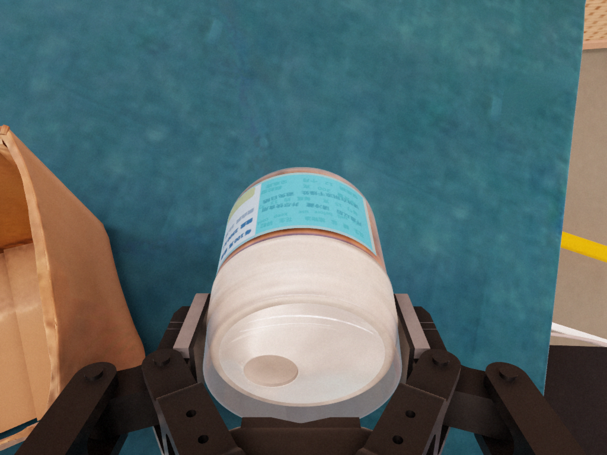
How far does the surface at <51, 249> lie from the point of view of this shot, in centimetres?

approximately 17.2 centimetres

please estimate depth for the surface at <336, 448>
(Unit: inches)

approximately 4.2 inches

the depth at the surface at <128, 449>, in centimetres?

approximately 28.7 centimetres

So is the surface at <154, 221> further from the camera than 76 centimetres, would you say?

no

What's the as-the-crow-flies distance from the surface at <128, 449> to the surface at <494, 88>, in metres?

approximately 0.397 metres

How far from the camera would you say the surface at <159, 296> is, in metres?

approximately 0.312 metres

